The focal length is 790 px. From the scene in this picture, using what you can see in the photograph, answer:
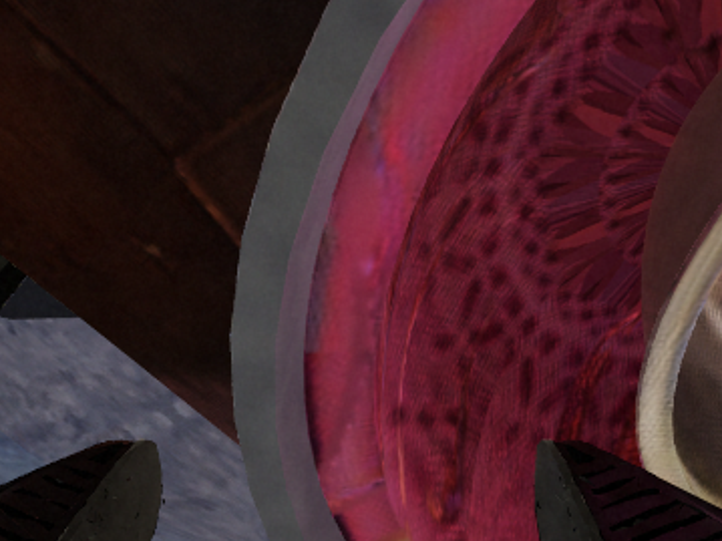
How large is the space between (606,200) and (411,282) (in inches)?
2.93

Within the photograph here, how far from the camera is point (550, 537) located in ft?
0.303

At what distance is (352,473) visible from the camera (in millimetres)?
167

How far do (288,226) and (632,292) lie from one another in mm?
165

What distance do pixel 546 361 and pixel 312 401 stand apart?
12.8 cm

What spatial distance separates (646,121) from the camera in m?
0.224

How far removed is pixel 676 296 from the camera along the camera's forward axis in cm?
14.9

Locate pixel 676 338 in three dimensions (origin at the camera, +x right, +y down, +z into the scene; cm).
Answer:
(6.3, 1.4, 15.5)

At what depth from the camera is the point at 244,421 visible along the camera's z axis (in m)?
0.156

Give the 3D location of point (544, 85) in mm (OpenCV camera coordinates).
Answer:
(48, -48, 212)

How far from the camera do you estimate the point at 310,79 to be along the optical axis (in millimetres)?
116

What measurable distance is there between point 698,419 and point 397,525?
0.100 m

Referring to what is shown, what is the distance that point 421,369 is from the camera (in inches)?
8.40

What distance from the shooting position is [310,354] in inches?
5.81

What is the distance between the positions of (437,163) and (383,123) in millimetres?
72

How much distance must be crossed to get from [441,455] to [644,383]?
7.3 centimetres

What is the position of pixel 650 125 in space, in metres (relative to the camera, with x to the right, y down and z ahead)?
(0.082, -0.040, 0.225)

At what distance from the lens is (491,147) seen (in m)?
0.215
